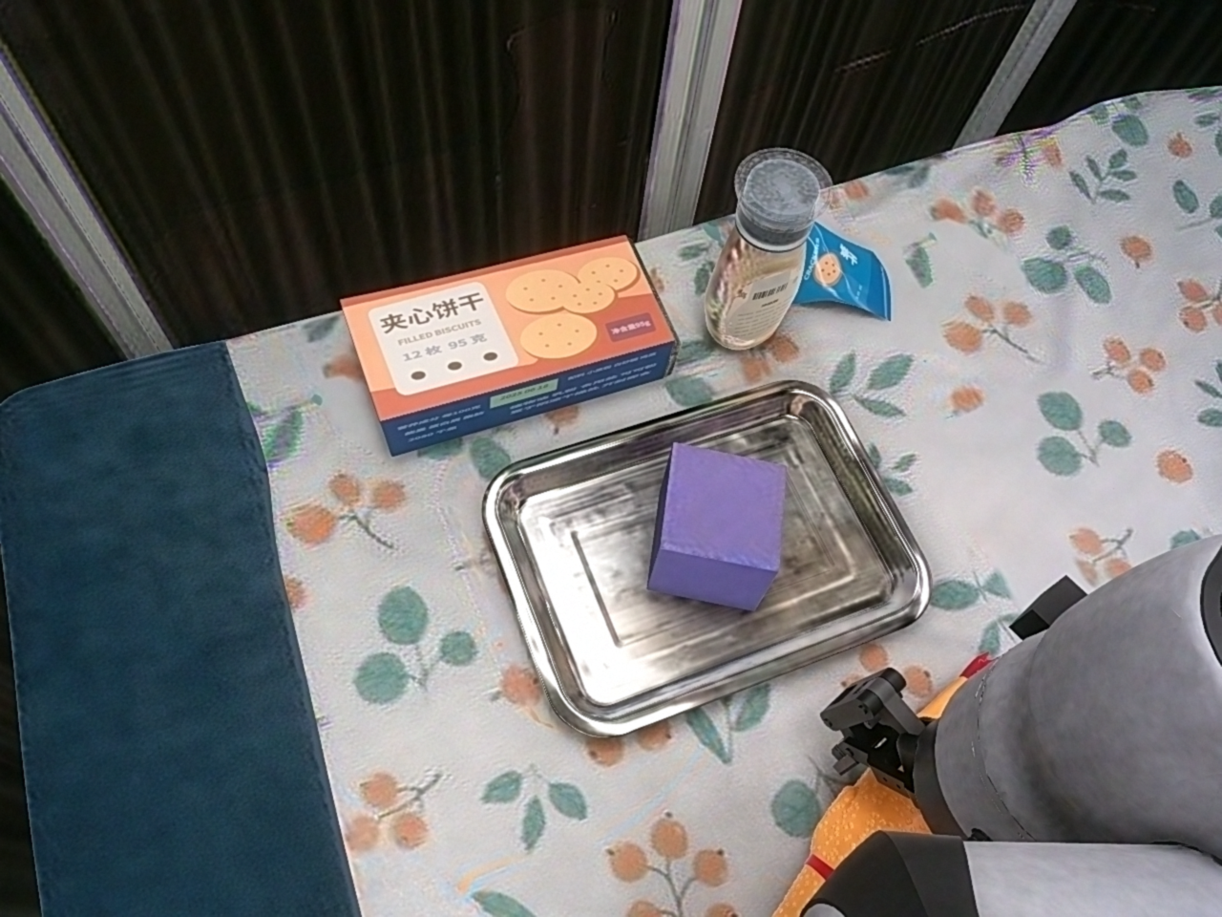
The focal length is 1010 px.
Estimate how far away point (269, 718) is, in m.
0.583
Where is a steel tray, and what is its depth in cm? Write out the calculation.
Location: (853, 537)
Endpoints: (517, 617), (884, 484)
Size in the image = sqrt((884 - 517)^2 + (617 - 484)^2) = 390 px
Physical size ≈ 25.4 cm
Depth = focal length * physical size / size in the image = 1010 * 25.4 / 390 = 65.8 cm
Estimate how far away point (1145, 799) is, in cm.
28.6
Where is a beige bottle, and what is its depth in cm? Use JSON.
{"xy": [740, 272], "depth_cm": 64.3}
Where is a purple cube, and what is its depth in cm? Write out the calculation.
Location: (702, 516)
Endpoints: (705, 601), (734, 454)
Size in the image = sqrt((734 - 705)^2 + (601 - 454)^2) = 150 px
Physical size ≈ 9.5 cm
Depth = focal length * physical size / size in the image = 1010 * 9.5 / 150 = 64.0 cm
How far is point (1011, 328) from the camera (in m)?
0.749
